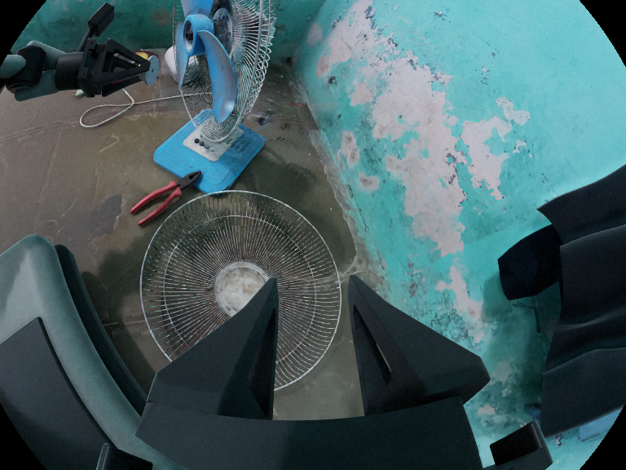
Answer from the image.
Estimate the camera's range to the fan blade cap nut near x=152, y=79.
26.1 cm
How much distance separates the camera from the red handled pliers near x=182, y=184?
49.7 cm
Is the spot at x=495, y=151 or is the white back wire guard near x=227, y=8 the farther one from the camera?
the spot at x=495, y=151
Work out how far the spot at x=328, y=204 is from the camera's viewpoint.
71.2 cm
For this image, determine the depth of the spot at x=360, y=250.
69.6 cm
